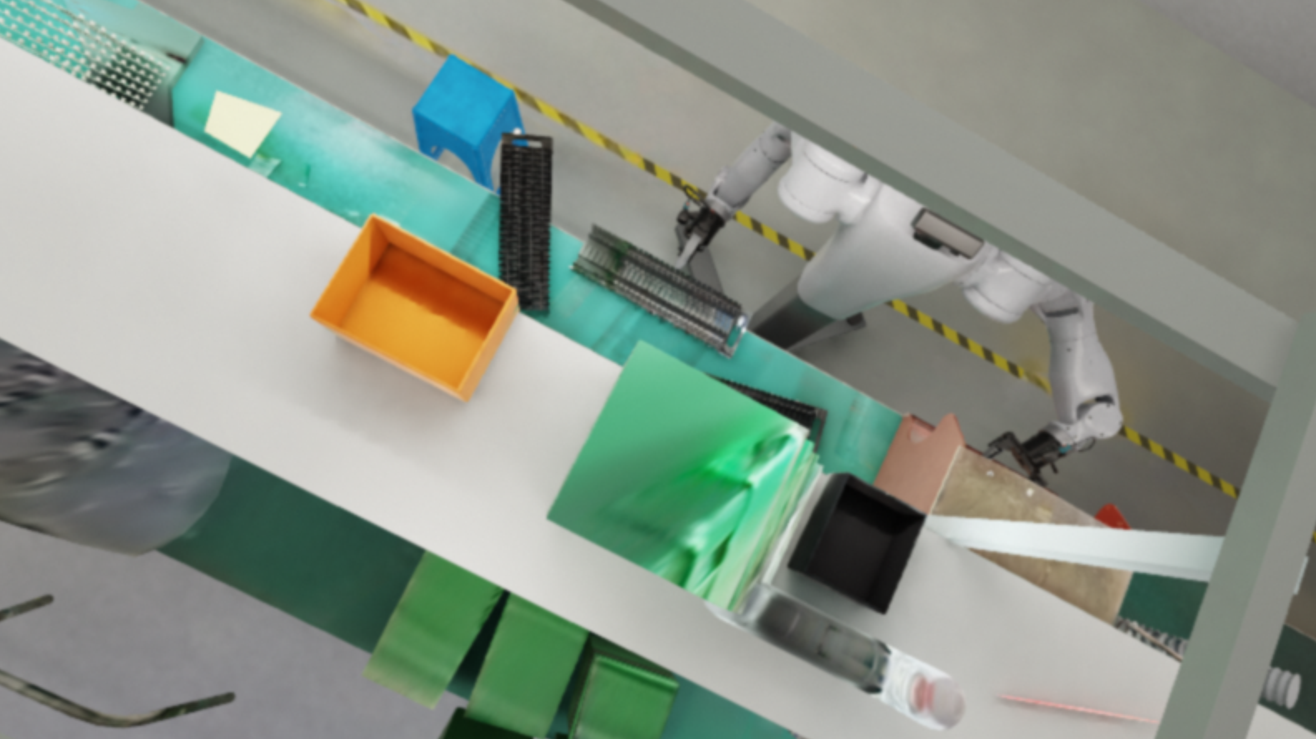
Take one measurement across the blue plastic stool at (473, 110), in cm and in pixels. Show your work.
True size ≈ 24.8 cm
Opposite edges: (450, 152), (492, 78)
Size in the image = √((492 - 450)² + (152 - 78)²) = 85 px
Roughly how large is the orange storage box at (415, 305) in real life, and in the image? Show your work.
True size ≈ 25.4 cm
Opposite edges: (339, 265), (496, 349)
Size in the image = √((496 - 339)² + (349 - 265)²) = 178 px
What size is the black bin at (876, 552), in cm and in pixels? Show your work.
True size ≈ 18.4 cm
Opposite edges: (834, 592), (881, 489)
Size in the image = √((881 - 834)² + (592 - 489)²) = 113 px
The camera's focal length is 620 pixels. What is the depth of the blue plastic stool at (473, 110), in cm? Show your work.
Distance = focal length · true size / size in the image = 620 · 24.8 / 85 = 180.9 cm
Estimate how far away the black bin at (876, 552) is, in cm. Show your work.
Distance = focal length · true size / size in the image = 620 · 18.4 / 113 = 101.0 cm
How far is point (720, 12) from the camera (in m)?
0.60
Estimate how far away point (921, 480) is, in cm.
137.7
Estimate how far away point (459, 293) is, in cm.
101.3
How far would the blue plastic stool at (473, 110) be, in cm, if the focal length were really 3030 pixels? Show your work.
Distance = focal length · true size / size in the image = 3030 · 24.8 / 85 = 884.0 cm
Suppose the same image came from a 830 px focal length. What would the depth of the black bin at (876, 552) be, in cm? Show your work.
Distance = focal length · true size / size in the image = 830 · 18.4 / 113 = 135.2 cm
